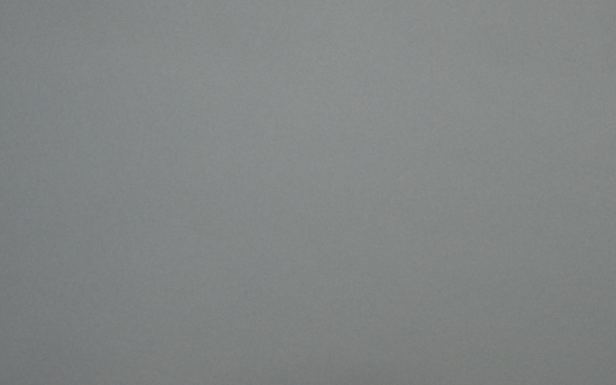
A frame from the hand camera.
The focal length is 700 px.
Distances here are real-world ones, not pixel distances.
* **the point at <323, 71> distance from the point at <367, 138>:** 1.6 centimetres
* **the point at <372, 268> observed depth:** 13.9 centimetres
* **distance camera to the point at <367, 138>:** 13.7 centimetres
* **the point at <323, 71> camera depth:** 13.6 centimetres
